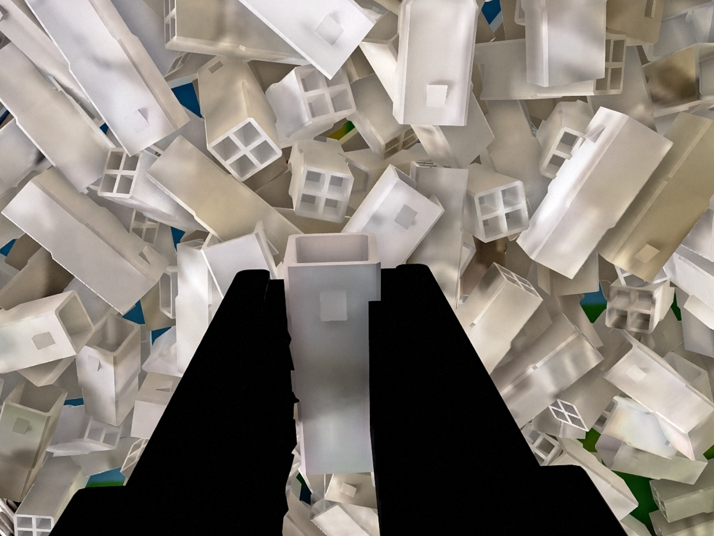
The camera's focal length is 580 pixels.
The white connector at column 654, row 383 — depth? Give it in cm.
12.2
camera to the surface at column 555, row 269 distance pls
Give it in cm.
9.7
Tell me how far into the scene the surface at column 78, row 257 sits, measured from the camera. Give it in cm.
10.1
